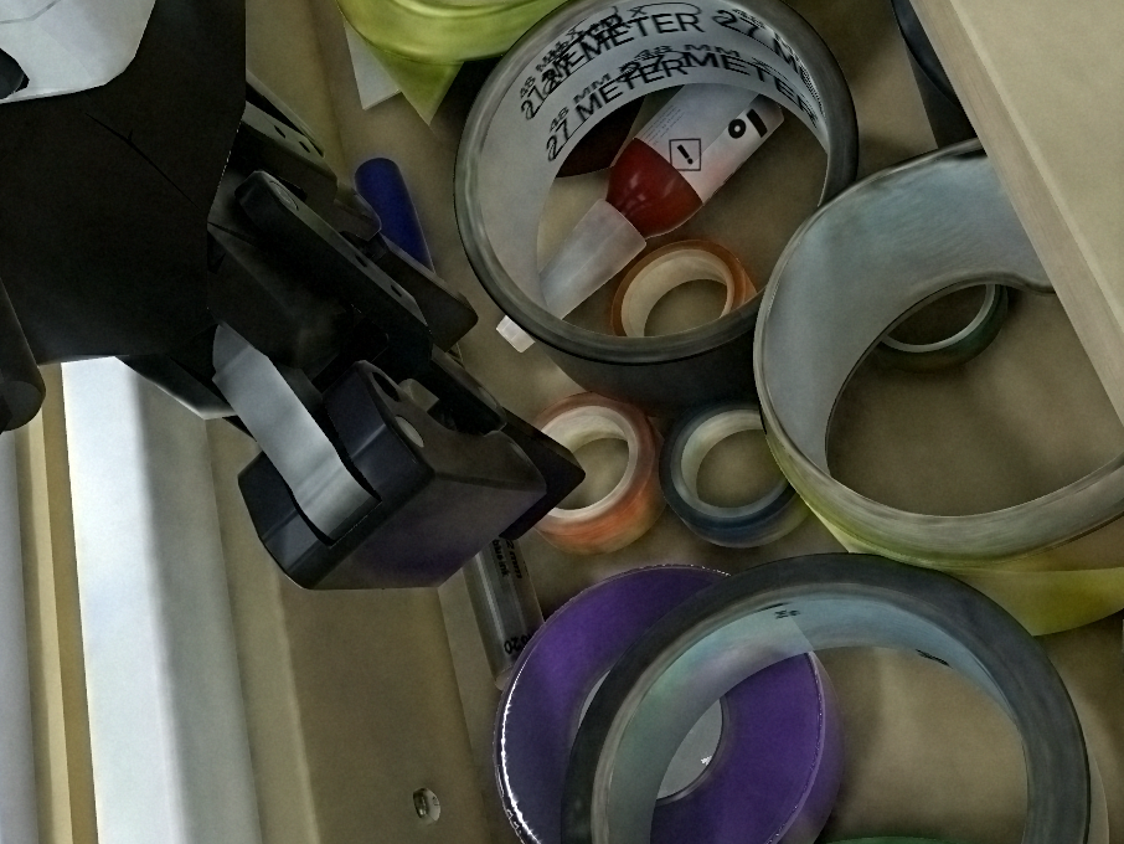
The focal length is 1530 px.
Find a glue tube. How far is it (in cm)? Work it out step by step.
Position in the image: (740, 118)
Opposite edges: (625, 217), (746, 89)
Span in the image = √((746 − 625)² + (217 − 89)²) = 176 px
True span ≈ 4.2 cm
Distance = focal length × true span ÷ span in the image = 1530 × 4.2 ÷ 176 = 36.5 cm
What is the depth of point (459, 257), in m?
0.42
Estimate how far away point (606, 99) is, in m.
0.37
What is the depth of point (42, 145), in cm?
18.7
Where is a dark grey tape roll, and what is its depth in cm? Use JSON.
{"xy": [682, 664], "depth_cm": 29.7}
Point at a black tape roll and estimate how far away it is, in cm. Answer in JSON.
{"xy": [737, 31], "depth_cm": 33.7}
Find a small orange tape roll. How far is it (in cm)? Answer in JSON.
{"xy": [575, 420], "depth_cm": 36.7}
